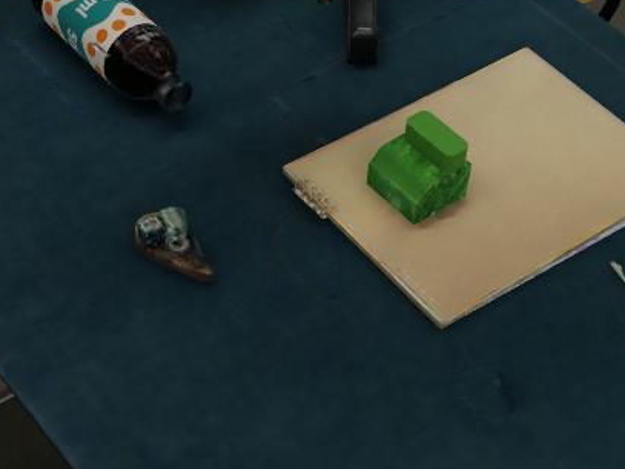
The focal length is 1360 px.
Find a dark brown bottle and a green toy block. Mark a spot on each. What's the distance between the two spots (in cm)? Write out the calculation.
Dark brown bottle: pixel (72, 6), depth ≈ 120.8 cm
Green toy block: pixel (423, 177), depth ≈ 112.3 cm
Offset across the image ≈ 34.7 cm
Depth offset = 120.8 − 112.3 = 8.5 cm
Distance = √(offset across the image² + depth offset²) = √(34.7² + 8.5²) = 35.7 cm
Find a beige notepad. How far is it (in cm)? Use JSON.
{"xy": [553, 194], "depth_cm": 117.6}
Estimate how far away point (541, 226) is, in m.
1.150
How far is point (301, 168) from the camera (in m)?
1.172
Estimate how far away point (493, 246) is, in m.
1.131
